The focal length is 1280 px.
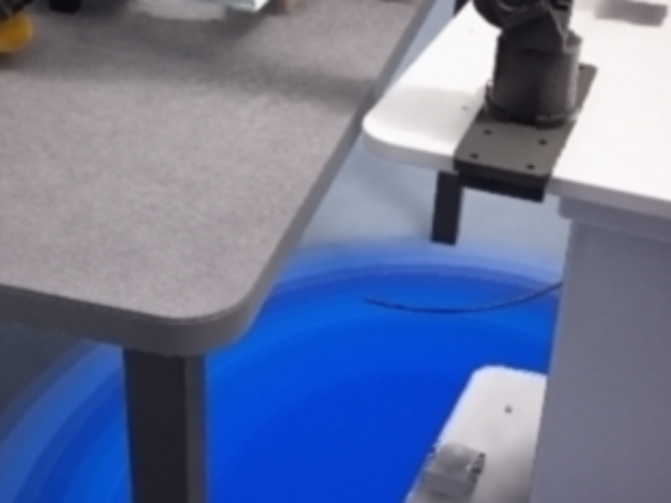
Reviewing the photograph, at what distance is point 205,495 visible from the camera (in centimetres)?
95.3

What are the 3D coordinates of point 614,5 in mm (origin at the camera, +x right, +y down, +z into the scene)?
(258, -229, 1211)

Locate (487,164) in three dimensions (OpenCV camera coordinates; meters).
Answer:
(0.105, -0.060, 0.897)

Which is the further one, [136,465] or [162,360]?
[136,465]

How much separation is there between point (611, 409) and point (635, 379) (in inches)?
1.66

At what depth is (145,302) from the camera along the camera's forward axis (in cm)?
77.4

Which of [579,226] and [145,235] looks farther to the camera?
[579,226]

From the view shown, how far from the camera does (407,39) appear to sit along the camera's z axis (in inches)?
45.98

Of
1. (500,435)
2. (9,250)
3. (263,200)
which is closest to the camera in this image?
(9,250)

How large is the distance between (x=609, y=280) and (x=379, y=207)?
50.66 inches

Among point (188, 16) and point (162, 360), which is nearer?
point (162, 360)

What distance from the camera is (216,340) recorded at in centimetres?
77.9

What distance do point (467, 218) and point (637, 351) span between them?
1.24m

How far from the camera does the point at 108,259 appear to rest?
0.81 metres

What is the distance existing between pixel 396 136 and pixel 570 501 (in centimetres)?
46.4

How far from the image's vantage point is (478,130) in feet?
3.09

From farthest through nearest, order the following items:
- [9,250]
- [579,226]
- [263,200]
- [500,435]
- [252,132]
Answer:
[500,435], [579,226], [252,132], [263,200], [9,250]

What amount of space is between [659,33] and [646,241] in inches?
8.01

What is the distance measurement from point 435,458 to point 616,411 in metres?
0.41

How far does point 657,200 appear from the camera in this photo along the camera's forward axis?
90.4 centimetres

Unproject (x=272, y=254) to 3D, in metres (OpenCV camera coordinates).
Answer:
(-0.041, 0.002, 0.827)

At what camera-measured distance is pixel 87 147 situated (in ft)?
3.08

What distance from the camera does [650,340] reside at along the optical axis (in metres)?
1.12
